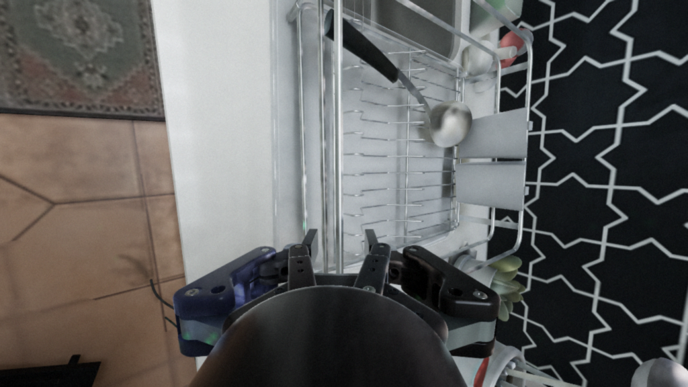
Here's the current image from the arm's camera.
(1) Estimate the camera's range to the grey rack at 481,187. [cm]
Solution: ~41.4 centimetres
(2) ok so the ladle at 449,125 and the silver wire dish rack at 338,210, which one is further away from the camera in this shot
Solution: the ladle
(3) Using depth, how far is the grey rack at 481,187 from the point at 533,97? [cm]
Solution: ~28.0 centimetres
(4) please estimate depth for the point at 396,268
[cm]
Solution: ~14.5 centimetres
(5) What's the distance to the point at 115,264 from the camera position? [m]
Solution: ~0.936 metres
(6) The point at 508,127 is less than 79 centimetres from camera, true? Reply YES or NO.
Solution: YES
